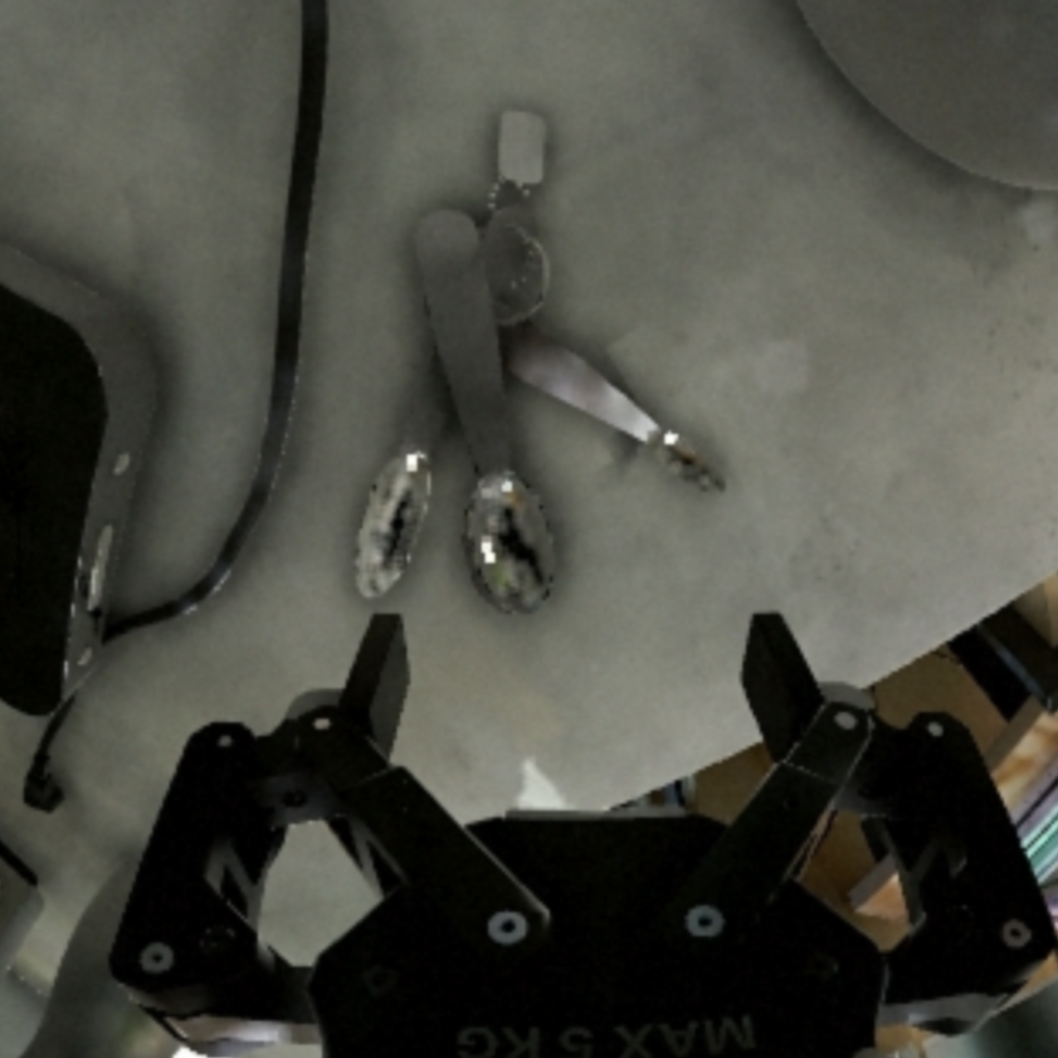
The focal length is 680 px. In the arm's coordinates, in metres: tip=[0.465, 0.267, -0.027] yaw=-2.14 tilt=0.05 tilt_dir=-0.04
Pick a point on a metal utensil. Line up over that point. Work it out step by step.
Metal utensil: pixel (473, 334)
Going straight down, the gripper lands at: (574, 538)
Offset right in the image ≈ -0.030 m
Offset up in the image ≈ 0.067 m
Image right, in the arm's axes = (cos(yaw), sin(yaw)) = (cos(-2.14), sin(-2.14)) = (-0.539, -0.842)
Image up, in the arm's axes = (-sin(yaw), cos(yaw)) = (0.842, -0.539)
Move = offset right × image right + offset up × image up = -0.030 × (-0.539, -0.842) + 0.067 × (0.842, -0.539) = (0.073, -0.011) m
New position = tip + move = (0.465, 0.267) + (0.073, -0.011) = (0.538, 0.256) m
Length of the move = √(0.073² + (-0.011)²) = 0.074 m
Lined up before moving (within 0.02 m)? 0.074 ≥ 0.02, so no
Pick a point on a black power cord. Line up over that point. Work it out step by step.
Black power cord: pixel (313, 1)
Going straight down, the gripper lands at: (574, 538)
Offset right in the image ≈ -0.065 m
Offset up in the image ≈ 0.159 m
Image right, in the arm's axes = (cos(yaw), sin(yaw)) = (cos(-2.14), sin(-2.14)) = (-0.539, -0.842)
Image up, in the arm's axes = (-sin(yaw), cos(yaw)) = (0.842, -0.539)
Move = offset right × image right + offset up × image up = -0.065 × (-0.539, -0.842) + 0.159 × (0.842, -0.539) = (0.169, -0.031) m
New position = tip + move = (0.465, 0.267) + (0.169, -0.031) = (0.634, 0.236) m
Length of the move = √(0.169² + (-0.031)²) = 0.172 m
Lined up before moving (within 0.02 m)? 0.172 ≥ 0.02, so no
